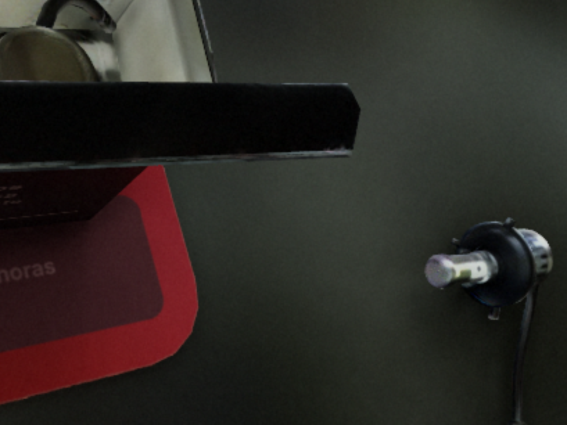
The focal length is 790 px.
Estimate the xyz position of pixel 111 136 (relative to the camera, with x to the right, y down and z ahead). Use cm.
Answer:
(-3.3, -1.5, 14.8)

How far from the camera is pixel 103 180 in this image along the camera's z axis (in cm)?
26.5

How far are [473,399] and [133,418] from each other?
17.7 cm

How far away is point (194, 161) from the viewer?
162 mm

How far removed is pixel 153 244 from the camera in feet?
1.05

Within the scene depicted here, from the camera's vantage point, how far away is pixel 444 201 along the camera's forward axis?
428 millimetres

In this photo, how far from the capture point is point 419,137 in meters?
0.43

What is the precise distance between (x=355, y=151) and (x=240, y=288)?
0.11 metres

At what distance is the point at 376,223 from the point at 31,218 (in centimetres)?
17.8

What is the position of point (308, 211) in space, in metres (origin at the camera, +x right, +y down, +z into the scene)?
(0.011, -0.001, 0.375)

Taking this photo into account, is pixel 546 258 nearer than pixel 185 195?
No

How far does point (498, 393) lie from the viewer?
0.40 m

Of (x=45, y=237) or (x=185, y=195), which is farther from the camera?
(x=185, y=195)

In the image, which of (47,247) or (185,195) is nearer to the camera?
(47,247)

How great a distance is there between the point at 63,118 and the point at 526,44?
43.5 cm

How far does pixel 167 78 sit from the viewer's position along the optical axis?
246 mm

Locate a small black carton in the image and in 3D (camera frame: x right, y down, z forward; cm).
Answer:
(7,151), at (-5.0, -1.1, 13.9)

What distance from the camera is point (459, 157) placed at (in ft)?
1.47
